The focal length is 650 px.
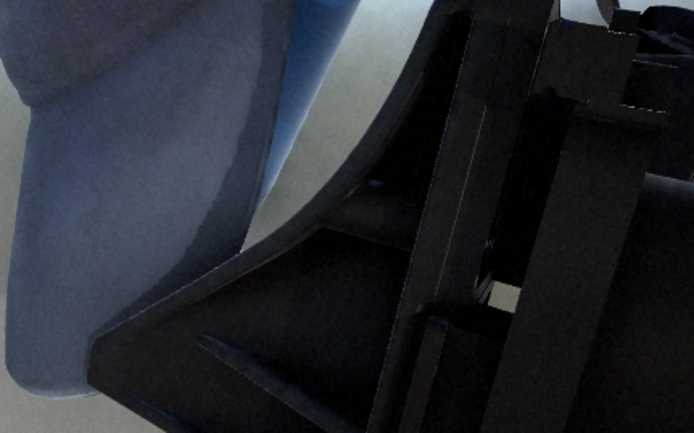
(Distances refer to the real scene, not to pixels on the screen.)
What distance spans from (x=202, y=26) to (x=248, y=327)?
0.07m

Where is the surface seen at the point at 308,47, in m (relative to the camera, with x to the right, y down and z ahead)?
(-0.012, -0.052, 0.201)

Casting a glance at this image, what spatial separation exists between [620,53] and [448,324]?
4.5cm

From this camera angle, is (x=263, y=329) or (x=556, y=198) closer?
(x=556, y=198)

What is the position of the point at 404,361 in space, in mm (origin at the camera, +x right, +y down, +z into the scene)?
(9, 23, 106)

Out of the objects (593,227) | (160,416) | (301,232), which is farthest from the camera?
(160,416)

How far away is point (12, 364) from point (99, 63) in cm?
9.2

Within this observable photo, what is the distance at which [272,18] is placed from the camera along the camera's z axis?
142mm

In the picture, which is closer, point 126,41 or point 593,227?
point 593,227

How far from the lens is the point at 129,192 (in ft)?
0.49

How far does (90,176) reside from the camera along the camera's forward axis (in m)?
0.16

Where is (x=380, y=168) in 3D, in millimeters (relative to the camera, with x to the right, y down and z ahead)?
(6, -9, 120)

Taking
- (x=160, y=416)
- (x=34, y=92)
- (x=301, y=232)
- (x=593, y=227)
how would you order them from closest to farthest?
(x=593, y=227) → (x=301, y=232) → (x=160, y=416) → (x=34, y=92)

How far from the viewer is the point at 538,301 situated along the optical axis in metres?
0.09

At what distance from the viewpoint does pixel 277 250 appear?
0.401 feet

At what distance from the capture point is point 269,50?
0.465ft

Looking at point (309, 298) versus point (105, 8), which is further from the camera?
point (105, 8)

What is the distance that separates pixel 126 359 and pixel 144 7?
0.273 ft

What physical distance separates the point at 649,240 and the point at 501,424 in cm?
3.5

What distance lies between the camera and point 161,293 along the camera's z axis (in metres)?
0.15

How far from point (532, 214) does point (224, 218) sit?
65mm

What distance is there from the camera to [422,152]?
120 mm

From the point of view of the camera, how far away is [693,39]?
442mm
